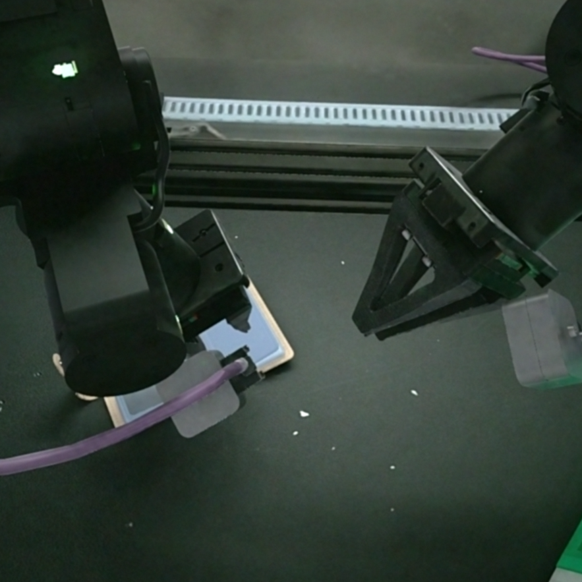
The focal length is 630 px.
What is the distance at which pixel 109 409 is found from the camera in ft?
1.65

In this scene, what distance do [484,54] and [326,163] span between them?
0.19 metres

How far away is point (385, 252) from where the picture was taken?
364 mm

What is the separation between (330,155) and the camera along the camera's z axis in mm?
705

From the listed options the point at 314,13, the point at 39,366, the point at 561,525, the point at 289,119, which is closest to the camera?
the point at 561,525

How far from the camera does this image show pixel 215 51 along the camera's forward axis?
2.633 feet

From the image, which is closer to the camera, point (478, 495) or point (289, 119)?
point (478, 495)

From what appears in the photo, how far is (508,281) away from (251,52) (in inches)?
22.57

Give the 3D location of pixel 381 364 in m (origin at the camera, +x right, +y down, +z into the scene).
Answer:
(0.077, 0.063, 0.540)

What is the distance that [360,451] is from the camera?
493 millimetres

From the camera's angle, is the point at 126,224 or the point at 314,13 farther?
the point at 314,13

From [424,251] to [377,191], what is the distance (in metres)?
0.36

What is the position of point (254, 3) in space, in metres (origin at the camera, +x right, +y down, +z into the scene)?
(-0.050, -0.392, 0.871)

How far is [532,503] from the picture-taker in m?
0.47

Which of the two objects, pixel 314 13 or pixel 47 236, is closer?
pixel 47 236

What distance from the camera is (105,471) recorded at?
1.566 ft

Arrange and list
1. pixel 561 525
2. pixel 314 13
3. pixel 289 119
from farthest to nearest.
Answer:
1. pixel 314 13
2. pixel 289 119
3. pixel 561 525

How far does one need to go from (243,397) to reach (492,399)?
0.777ft

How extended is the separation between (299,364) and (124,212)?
282 millimetres

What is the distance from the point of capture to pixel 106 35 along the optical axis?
0.26 meters

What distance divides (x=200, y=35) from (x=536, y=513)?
67.8 cm

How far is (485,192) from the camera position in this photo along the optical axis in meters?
0.33

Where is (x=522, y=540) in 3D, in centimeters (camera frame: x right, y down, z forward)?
(16.6, 17.9, 45.6)
